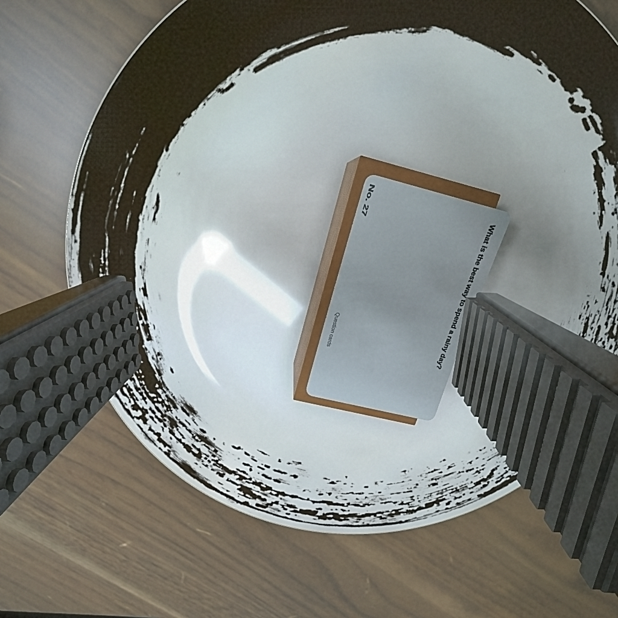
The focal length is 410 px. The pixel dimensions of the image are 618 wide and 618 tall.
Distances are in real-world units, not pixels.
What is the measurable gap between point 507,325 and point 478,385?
16mm

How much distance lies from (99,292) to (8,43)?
0.496ft

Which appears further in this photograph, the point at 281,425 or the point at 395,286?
the point at 281,425

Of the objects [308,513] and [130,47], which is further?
[308,513]

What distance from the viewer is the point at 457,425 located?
214mm

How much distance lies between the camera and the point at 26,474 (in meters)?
0.058

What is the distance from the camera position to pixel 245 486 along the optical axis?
20.8 centimetres

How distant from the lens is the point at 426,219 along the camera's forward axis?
0.145m

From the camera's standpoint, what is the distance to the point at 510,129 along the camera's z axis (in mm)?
174

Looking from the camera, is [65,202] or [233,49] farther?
[65,202]

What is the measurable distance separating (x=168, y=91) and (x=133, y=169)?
34 mm

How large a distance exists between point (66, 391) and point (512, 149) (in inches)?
7.40

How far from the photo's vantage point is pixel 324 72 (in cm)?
16.5

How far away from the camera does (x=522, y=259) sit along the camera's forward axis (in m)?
0.191

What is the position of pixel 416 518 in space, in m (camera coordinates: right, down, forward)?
(0.056, 0.110, 0.214)

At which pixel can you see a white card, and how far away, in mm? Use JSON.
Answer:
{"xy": [369, 328], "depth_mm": 156}

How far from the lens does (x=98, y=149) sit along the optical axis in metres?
0.158

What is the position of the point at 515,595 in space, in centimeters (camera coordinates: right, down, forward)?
(13.0, 18.1, 25.6)
